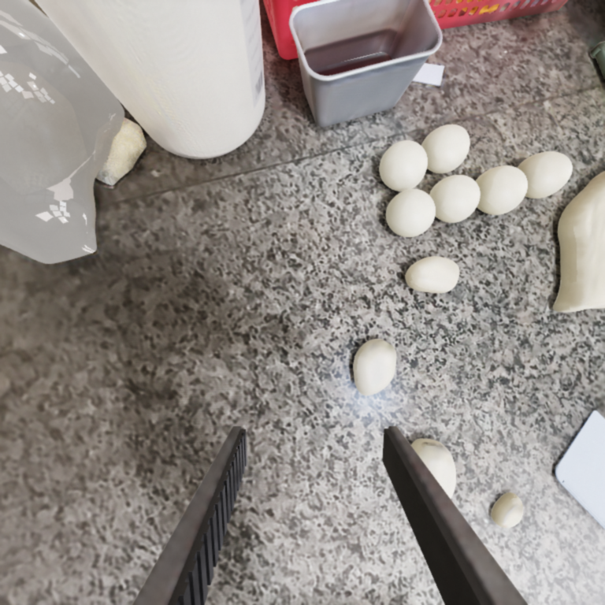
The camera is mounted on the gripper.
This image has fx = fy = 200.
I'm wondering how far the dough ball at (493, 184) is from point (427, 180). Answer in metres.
roughly 0.067 metres
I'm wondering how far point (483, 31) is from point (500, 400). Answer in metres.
roughly 0.496 metres
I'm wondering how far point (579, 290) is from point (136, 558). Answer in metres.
roughly 0.552 metres
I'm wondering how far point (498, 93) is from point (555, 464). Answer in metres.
roughly 0.467 metres
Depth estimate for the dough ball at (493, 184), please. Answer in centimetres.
roughly 22.4 centimetres
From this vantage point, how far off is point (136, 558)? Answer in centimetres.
roughly 20.2 centimetres
